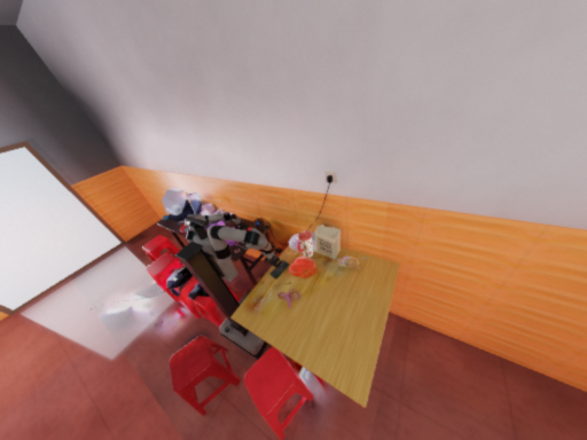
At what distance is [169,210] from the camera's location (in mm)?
2644

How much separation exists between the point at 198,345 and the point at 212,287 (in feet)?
1.760

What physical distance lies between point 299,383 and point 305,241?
0.932 metres

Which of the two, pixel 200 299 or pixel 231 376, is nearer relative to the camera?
pixel 231 376

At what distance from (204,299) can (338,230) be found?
1384 millimetres

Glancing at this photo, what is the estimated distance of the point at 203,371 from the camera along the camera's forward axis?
134.6 centimetres

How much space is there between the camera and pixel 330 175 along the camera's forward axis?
1.272 m

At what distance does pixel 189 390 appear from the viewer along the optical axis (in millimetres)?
1331

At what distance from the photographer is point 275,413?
115.1 cm

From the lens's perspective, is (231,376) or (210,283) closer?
(210,283)

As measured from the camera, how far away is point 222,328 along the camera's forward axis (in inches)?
72.14

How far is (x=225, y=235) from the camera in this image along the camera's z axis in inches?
43.56

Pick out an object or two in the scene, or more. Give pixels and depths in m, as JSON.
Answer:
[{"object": "red stool", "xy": [267, 389], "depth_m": 1.198}, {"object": "orange plastic bag", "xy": [302, 268], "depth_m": 1.505}]

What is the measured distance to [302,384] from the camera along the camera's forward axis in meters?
1.298

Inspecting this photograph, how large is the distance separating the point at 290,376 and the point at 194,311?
137.3 cm

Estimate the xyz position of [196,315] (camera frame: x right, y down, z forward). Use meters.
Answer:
(-1.070, 1.057, 2.136)

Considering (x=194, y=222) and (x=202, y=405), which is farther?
(x=202, y=405)

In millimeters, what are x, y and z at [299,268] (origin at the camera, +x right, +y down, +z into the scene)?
(49, 379, 1506)
